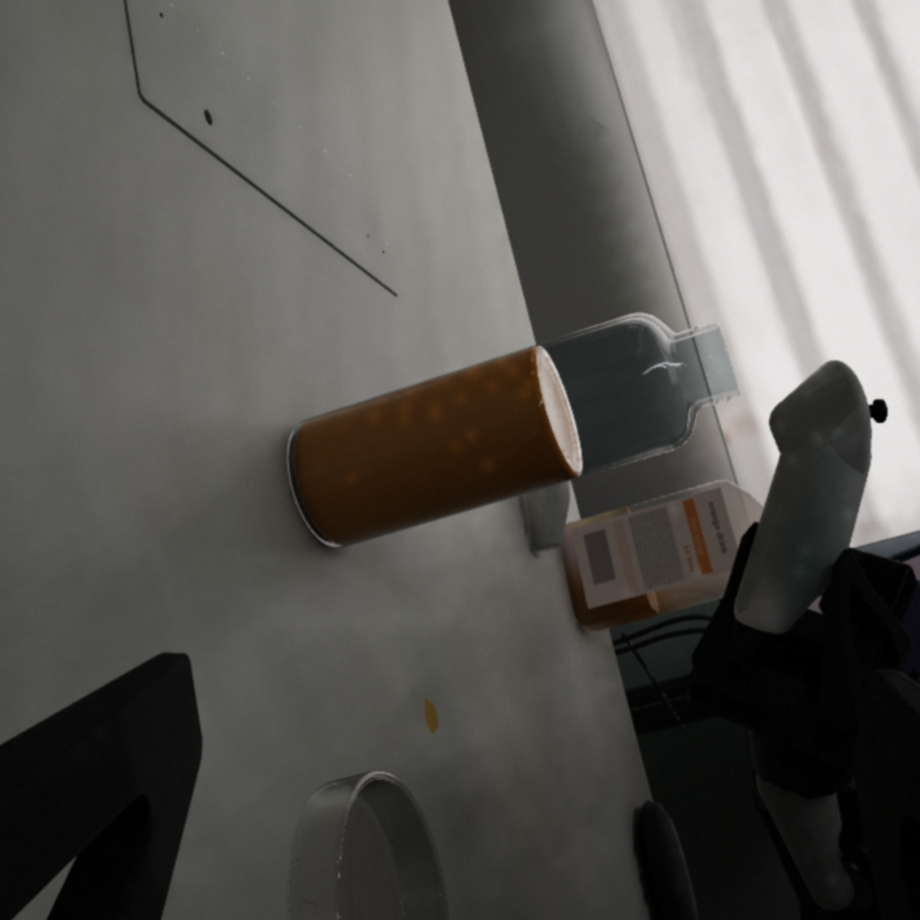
Across and up/down, how far is the clear petri dish at (x=376, y=842) from where the TCP is pointing in cm? Digits only. Positive means right and up.
-6.6, -26.2

What is the depth gap between the gripper fingertips and the clear petri dish at (x=376, y=842), along the approach direction only in cm? Digits only.
21.6

